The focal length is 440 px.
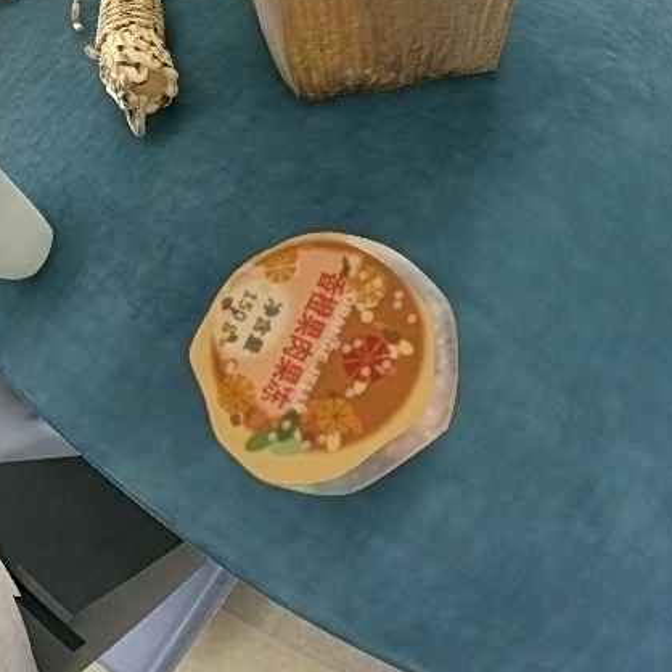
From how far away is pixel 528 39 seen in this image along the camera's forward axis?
23.4cm

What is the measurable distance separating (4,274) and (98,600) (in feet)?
0.674

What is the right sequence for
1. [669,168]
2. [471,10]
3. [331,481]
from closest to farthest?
[331,481] < [471,10] < [669,168]

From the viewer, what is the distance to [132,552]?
0.945 feet

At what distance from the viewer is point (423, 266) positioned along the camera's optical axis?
0.207 metres

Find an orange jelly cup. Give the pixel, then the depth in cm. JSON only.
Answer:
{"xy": [323, 381], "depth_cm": 14.4}

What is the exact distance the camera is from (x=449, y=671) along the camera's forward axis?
170 mm

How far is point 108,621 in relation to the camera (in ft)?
0.843

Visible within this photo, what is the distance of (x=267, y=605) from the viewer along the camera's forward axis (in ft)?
2.822

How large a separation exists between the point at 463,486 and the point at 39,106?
0.366 m

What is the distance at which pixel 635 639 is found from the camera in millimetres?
166

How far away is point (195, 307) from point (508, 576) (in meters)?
0.201

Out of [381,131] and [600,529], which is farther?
[381,131]

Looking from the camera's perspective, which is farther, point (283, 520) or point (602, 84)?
point (602, 84)

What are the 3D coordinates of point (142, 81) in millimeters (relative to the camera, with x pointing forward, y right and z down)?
(187, -98, -134)

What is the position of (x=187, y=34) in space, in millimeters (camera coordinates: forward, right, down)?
(244, -98, -210)

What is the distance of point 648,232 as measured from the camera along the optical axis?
20.7 centimetres

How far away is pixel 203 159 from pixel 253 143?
0.095 feet
